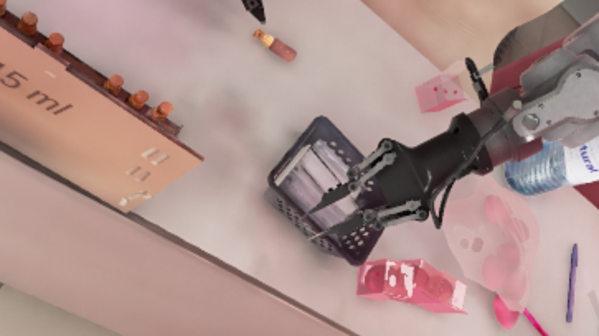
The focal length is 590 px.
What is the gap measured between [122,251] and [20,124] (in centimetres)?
25.1

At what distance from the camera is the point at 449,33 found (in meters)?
1.576

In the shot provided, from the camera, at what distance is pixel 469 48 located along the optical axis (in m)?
1.586

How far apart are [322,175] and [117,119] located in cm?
31.7

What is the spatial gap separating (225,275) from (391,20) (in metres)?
0.913

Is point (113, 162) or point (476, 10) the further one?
point (476, 10)

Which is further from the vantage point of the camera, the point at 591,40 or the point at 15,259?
the point at 15,259

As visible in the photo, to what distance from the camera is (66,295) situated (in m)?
1.172

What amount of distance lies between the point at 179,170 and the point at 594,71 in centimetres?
38.5

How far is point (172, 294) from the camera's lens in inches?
34.56

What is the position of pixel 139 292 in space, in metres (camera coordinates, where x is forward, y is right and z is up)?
(0.941, -0.227, -0.183)

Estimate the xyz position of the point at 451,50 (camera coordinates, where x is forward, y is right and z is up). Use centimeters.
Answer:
(153.6, 41.4, 32.0)

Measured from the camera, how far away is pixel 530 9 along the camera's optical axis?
1.523 metres

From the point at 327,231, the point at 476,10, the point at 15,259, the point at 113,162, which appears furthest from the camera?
the point at 476,10

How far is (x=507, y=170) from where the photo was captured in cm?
95.4

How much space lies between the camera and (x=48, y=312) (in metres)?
1.316

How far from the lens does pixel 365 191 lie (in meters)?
0.781
